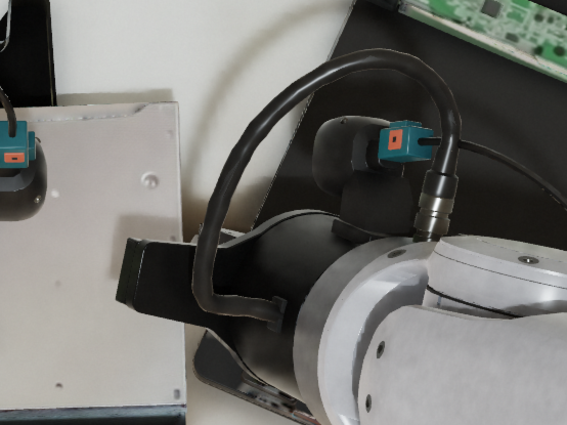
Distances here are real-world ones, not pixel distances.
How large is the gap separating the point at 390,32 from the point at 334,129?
0.218 metres

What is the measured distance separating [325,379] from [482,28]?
30.8 cm

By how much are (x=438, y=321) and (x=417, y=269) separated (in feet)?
0.263

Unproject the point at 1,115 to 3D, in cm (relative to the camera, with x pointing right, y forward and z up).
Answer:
(-11.2, 150.7, 3.9)

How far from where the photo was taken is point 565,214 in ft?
5.132

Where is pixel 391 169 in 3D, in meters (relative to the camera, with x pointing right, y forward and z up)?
(0.039, 1.365, 0.015)

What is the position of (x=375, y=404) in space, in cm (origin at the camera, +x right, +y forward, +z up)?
(3.0, 123.8, -6.2)

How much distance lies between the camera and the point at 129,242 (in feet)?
4.522

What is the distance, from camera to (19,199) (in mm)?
1353

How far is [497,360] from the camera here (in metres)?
1.183

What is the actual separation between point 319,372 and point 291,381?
0.049 m

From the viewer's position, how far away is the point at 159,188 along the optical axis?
1.495 metres

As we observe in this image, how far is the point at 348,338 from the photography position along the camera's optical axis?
4.275ft

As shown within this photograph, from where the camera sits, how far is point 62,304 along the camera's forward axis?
147.9 cm

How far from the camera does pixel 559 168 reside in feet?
5.154

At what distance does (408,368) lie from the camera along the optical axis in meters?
1.222
